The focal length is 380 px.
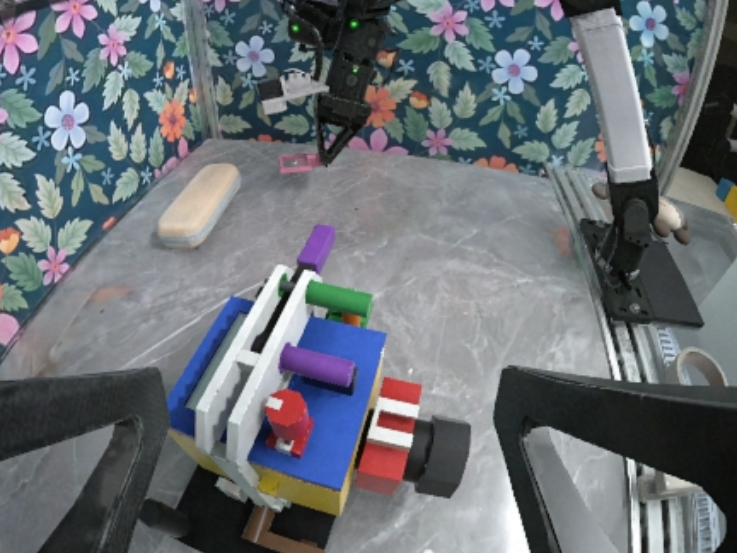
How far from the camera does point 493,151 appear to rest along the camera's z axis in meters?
0.721

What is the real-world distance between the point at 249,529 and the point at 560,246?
0.520 m

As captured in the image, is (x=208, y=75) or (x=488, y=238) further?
(x=208, y=75)

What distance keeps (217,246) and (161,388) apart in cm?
43.9

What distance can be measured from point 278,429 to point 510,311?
1.100 feet

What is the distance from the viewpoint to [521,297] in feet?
1.443

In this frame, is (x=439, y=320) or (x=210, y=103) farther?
(x=210, y=103)

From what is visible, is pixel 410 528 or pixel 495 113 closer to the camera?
pixel 410 528

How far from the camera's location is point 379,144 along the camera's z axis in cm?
75.8

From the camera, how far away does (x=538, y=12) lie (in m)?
0.507

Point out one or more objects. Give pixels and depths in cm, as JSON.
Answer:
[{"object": "red bracket", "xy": [383, 436], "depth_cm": 20.4}, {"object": "beige glasses case", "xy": [203, 202], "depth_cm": 47.3}, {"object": "red faceted cylinder", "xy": [294, 424], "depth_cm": 15.8}]

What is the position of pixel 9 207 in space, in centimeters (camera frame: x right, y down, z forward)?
(-45.8, -8.2, 32.5)

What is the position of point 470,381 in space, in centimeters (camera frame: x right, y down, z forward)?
(10.1, 10.4, 35.8)

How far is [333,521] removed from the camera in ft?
0.824

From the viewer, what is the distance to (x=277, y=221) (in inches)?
20.62

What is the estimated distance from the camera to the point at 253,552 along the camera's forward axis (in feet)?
0.742

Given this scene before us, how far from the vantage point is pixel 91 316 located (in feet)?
1.234

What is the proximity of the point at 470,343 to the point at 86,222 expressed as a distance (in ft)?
1.889
